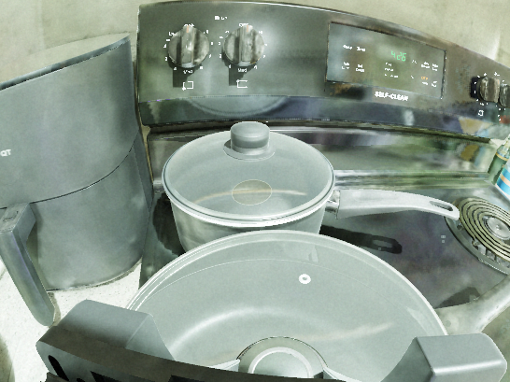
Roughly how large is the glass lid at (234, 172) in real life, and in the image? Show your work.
Real size ≈ 19.1 cm
Edge pixels: (161, 172), (334, 172)
Apparent size = 334 - 161 = 173 px
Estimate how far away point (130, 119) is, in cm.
31.7
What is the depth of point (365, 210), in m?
0.304
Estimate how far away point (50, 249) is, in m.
0.264
